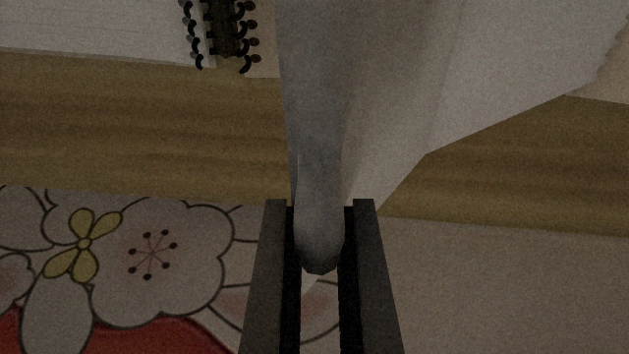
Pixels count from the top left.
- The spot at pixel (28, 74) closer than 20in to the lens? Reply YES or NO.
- YES
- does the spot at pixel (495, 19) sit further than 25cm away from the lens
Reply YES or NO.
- NO
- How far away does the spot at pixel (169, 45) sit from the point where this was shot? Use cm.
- ~25.6cm
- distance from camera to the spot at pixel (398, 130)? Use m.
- ~0.179m
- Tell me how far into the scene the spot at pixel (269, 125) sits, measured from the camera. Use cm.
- ~30.2cm
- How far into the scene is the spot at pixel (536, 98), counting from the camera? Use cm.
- ~23.4cm
